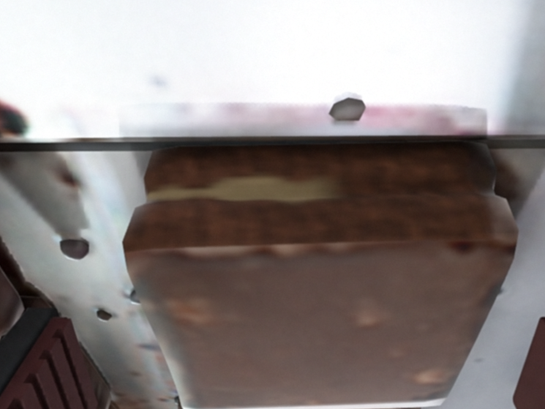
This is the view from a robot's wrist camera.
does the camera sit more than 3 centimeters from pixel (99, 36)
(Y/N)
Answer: Y
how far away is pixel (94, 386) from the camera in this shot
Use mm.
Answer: 136 millimeters
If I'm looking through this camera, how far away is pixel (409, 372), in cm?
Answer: 8.6 centimeters
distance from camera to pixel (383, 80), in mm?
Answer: 63 millimeters
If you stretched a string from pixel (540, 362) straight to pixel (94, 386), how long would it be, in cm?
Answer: 11.7 centimeters
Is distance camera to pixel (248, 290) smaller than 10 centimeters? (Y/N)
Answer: Y
